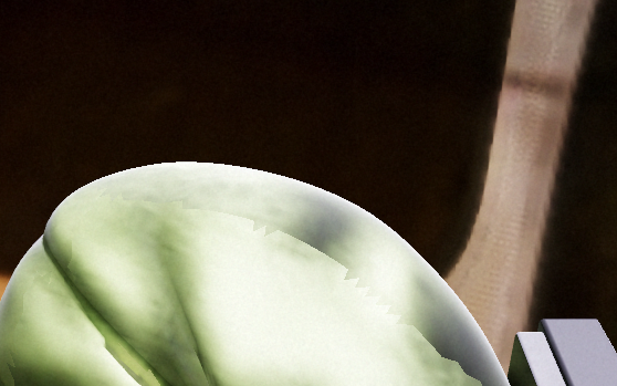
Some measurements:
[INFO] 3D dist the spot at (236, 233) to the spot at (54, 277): 2.0 centimetres.
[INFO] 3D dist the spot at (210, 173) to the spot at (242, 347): 2.5 centimetres.
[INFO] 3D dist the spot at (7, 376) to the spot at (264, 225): 3.1 centimetres.
